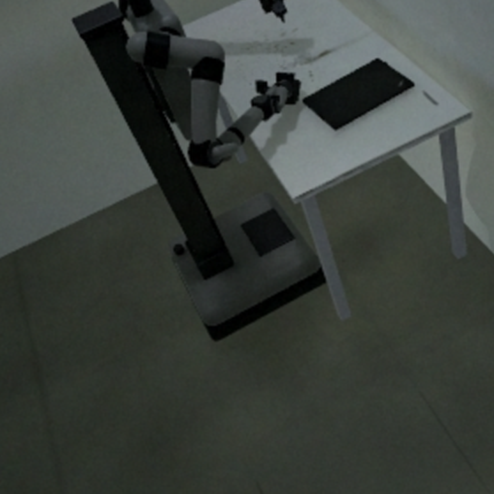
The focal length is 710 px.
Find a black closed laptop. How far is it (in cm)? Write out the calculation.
Position in the image: (333, 100)
Edges: (318, 114), (398, 71)
Span in the image = sqrt((398 - 318)^2 + (114 - 71)^2) = 91 px
Real span ≈ 30.8 cm
Distance from the camera = focal length * real span / span in the image = 710 * 30.8 / 91 = 240.3 cm
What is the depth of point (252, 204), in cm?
282.9
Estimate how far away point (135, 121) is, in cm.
212.0
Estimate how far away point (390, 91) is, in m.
2.284
